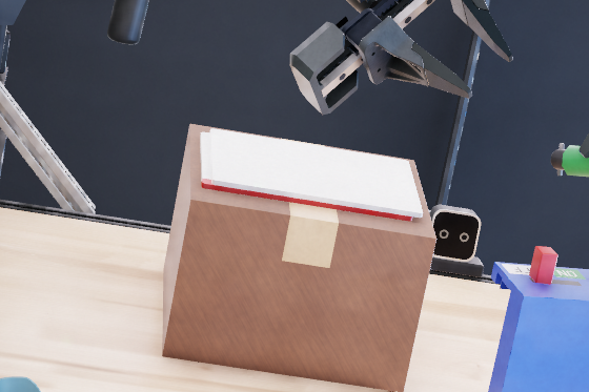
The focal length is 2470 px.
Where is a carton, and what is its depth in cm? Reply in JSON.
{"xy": [324, 301], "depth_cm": 183.9}
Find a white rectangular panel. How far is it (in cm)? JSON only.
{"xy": [245, 170], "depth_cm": 186.7}
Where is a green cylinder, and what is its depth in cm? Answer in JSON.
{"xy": [574, 165], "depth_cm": 163.8}
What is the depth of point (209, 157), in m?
1.90
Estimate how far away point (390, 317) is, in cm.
184.8
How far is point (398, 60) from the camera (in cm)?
167.9
